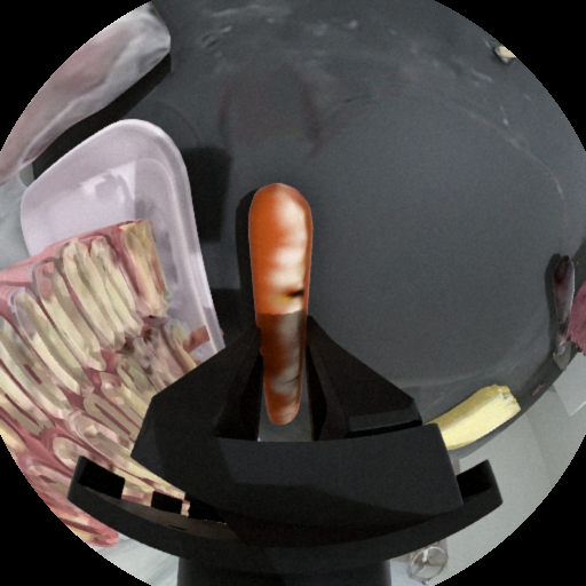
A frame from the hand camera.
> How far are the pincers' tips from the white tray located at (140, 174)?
Looks like 0.109 metres.
